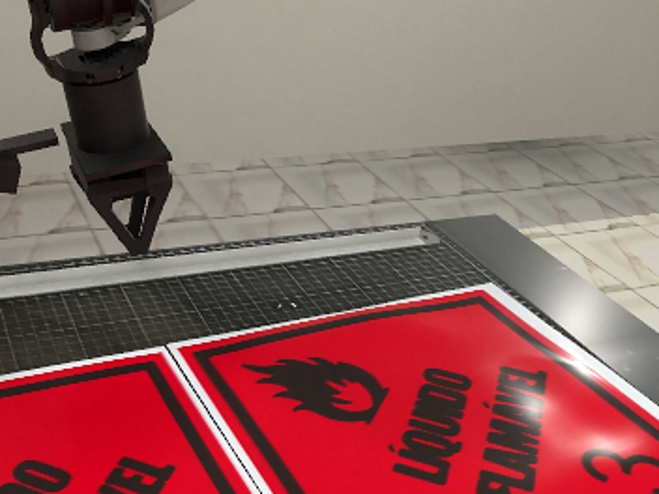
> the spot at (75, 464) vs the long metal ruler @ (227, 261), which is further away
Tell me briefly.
Looks like the long metal ruler @ (227, 261).
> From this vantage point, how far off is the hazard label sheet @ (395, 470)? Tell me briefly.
The hazard label sheet @ (395, 470) sits about 54.9 centimeters away.
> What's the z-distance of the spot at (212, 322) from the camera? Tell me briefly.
About 68.2 centimeters from the camera.
